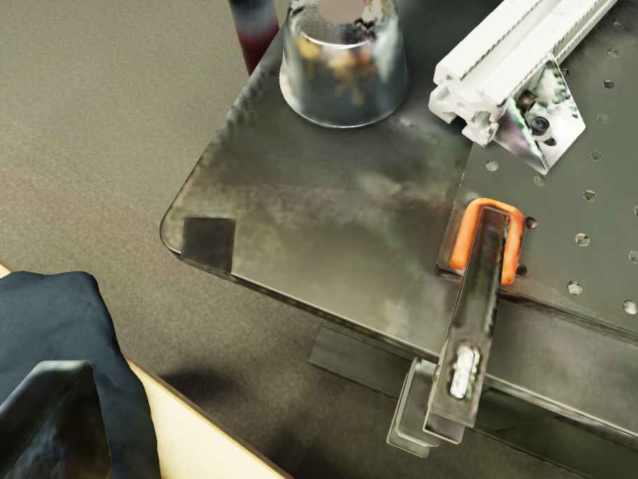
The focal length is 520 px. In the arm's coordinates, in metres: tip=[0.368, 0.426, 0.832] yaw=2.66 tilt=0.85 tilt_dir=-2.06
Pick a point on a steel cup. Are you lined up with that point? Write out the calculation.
Steel cup: at (345, 52)
Spot straight below the gripper: (356, 454)
Offset right in the picture ≈ -0.010 m
Offset up in the picture ≈ 0.161 m
Picture right, in the arm's axes = (cos(yaw), sin(yaw)) = (cos(2.66), sin(2.66)) = (-0.886, 0.463)
Picture up, in the arm's axes = (-sin(yaw), cos(yaw)) = (-0.463, -0.886)
Move = offset right × picture right + offset up × picture up = -0.010 × (-0.886, 0.463) + 0.161 × (-0.463, -0.886) = (-0.066, -0.147) m
Goal = tip + move = (0.368, 0.426) + (-0.066, -0.147) = (0.302, 0.279) m
Distance to move = √((-0.066)² + (-0.147)²) = 0.161 m
Lined up (within 0.02 m)? 0.161 ≥ 0.02, so no
